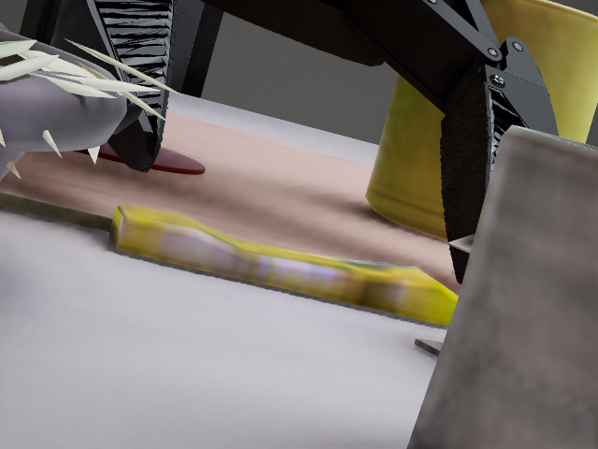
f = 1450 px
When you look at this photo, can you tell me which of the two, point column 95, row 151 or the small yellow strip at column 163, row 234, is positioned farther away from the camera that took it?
the small yellow strip at column 163, row 234
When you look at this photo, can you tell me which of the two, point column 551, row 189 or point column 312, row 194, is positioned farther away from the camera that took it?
point column 312, row 194
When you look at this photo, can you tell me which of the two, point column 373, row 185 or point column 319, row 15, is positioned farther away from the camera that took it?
point column 373, row 185
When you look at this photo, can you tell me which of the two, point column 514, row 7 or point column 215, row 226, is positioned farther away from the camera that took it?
point column 514, row 7
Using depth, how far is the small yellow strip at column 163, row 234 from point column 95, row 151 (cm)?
approximately 8 centimetres
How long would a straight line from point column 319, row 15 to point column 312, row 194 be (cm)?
approximately 13 centimetres
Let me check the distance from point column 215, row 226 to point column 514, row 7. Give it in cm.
approximately 18 centimetres
